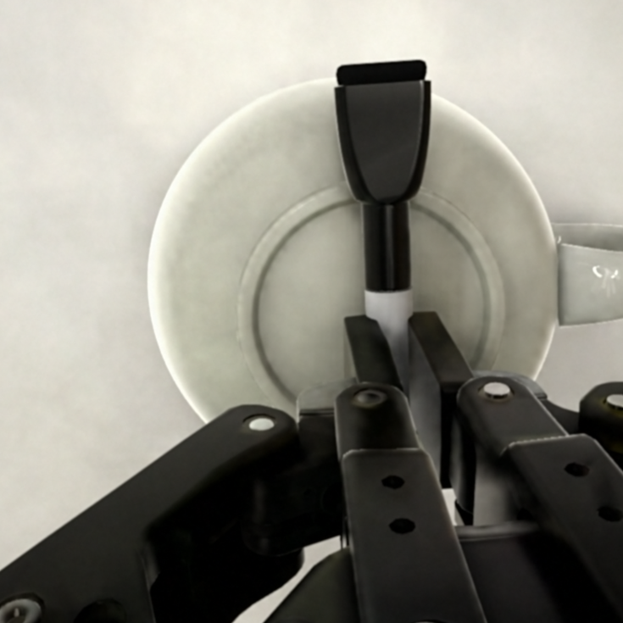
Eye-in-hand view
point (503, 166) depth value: 0.191 metres
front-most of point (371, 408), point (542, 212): point (371, 408)
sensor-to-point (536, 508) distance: 0.100 metres
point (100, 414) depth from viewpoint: 0.278 metres
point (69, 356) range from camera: 0.272 metres
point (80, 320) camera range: 0.270 metres
